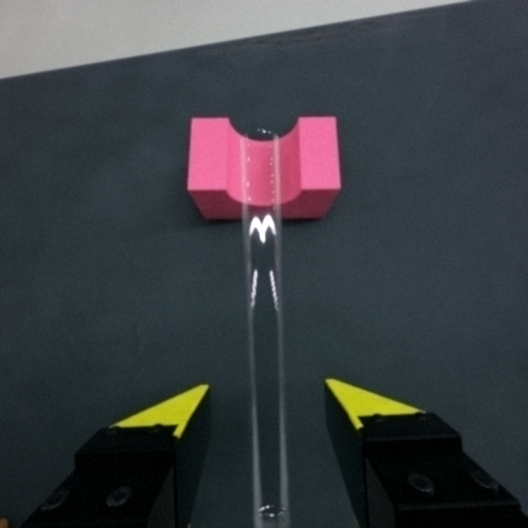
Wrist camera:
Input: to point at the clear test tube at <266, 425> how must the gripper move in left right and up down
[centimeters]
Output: Left by 0.1 centimeters, then down by 1.6 centimeters
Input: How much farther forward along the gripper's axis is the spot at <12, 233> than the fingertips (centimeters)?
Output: 6.2 centimeters
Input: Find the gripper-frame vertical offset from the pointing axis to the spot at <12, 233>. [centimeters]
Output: Up by 8.1 centimeters
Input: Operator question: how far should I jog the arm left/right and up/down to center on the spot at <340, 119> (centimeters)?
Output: Right by 5.3 centimeters, then up by 16.4 centimeters
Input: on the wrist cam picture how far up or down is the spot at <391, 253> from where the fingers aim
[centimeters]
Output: Up by 6.7 centimeters
